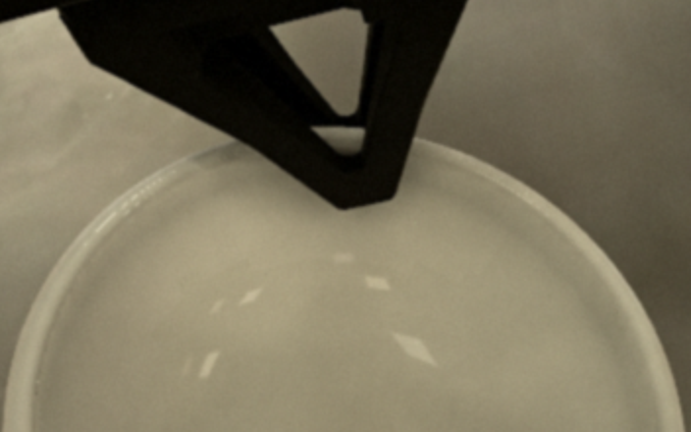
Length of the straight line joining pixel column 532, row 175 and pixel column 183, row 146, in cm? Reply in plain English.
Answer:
Measured in 3D, the distance from pixel column 532, row 175 to pixel column 183, row 146 is 16.4 centimetres.
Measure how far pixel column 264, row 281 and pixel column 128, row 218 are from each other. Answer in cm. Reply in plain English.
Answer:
Going straight from pixel column 264, row 281 to pixel column 128, row 218 covers 4.2 centimetres.
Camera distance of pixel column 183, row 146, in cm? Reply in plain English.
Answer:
The distance from the camera to pixel column 183, row 146 is 33.2 centimetres.
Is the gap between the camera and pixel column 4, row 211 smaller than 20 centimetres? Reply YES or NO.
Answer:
NO
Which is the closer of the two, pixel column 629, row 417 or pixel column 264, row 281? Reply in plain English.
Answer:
In the depth comparison of pixel column 629, row 417 and pixel column 264, row 281, the closer one is pixel column 629, row 417.
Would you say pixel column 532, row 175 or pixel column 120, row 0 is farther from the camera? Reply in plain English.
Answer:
Out of pixel column 532, row 175 and pixel column 120, row 0, the one further from the camera is pixel column 532, row 175.
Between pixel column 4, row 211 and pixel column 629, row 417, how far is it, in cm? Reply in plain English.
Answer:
Between pixel column 629, row 417 and pixel column 4, row 211, the distance is 25.7 centimetres.
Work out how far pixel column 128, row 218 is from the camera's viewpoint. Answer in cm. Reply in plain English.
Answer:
From where the picture was taken, pixel column 128, row 218 is about 14.7 centimetres away.
